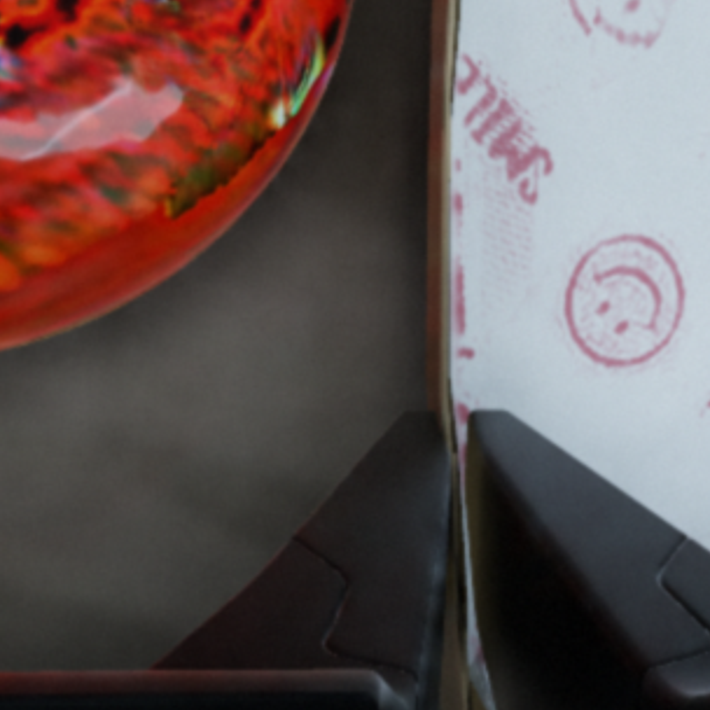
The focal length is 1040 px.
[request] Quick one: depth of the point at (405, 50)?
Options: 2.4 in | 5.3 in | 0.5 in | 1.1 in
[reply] 5.3 in
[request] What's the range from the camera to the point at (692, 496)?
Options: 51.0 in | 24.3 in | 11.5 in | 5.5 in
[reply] 5.5 in
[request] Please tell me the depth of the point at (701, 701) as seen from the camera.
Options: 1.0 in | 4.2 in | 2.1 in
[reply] 2.1 in
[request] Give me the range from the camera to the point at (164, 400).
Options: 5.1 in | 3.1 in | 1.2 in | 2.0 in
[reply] 5.1 in
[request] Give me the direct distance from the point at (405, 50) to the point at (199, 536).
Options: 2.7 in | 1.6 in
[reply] 2.7 in
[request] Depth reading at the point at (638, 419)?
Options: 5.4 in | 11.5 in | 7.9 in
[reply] 5.4 in
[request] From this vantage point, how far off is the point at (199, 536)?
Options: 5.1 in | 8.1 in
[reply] 5.1 in
